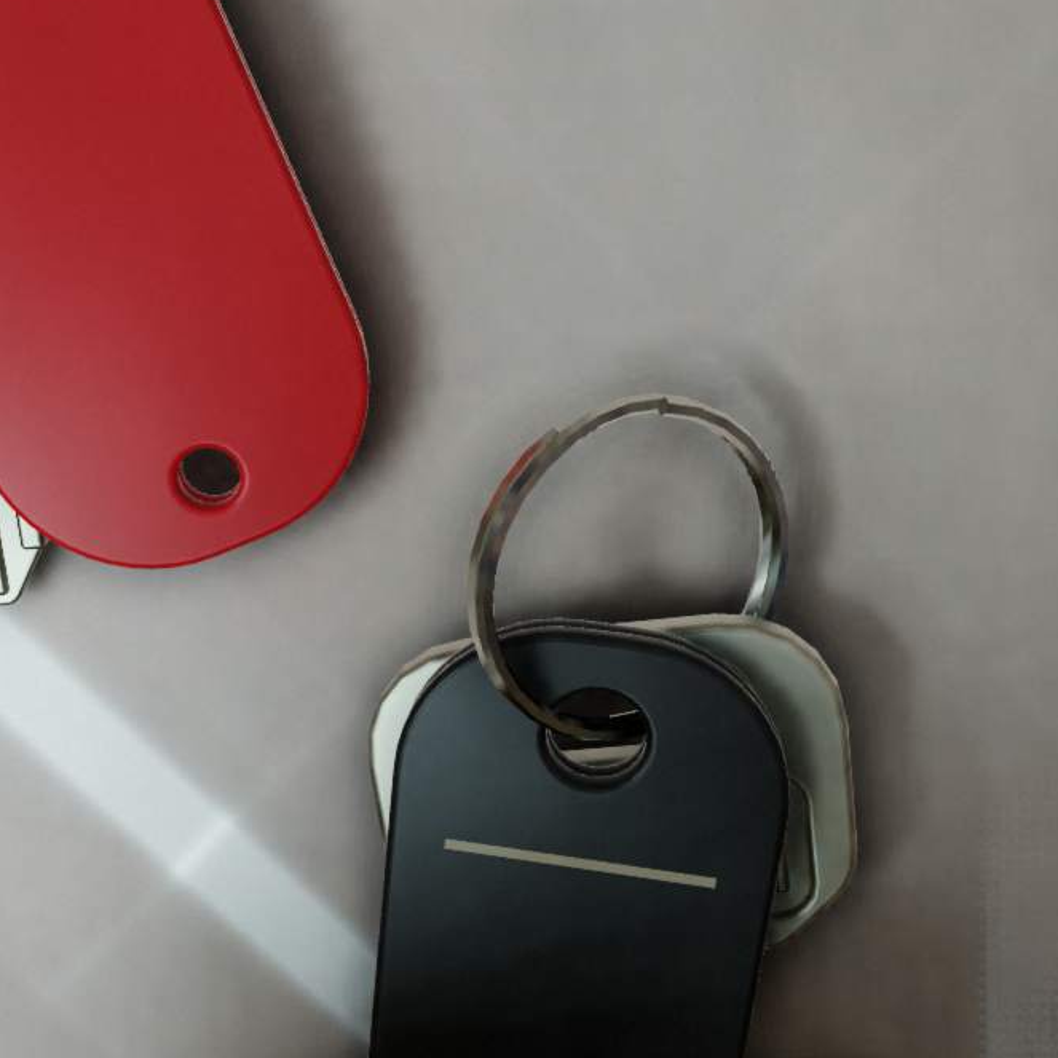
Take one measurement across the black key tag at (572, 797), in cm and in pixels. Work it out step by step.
Physical size ≈ 2.7 cm
Edge pixels: (375, 793), (853, 803)
Size in the image = √((853 − 375)² + (803 − 793)²) = 478 px
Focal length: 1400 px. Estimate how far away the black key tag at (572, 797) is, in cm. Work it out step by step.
Distance = focal length × physical size ÷ size in the image = 1400 × 2.7 ÷ 478 = 7.9 cm
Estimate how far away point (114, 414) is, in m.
0.074
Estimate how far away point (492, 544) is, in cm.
6.9
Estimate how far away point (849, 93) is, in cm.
7.5
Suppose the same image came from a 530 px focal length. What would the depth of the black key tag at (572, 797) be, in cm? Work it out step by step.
Distance = focal length × physical size ÷ size in the image = 530 × 2.7 ÷ 478 = 3.0 cm
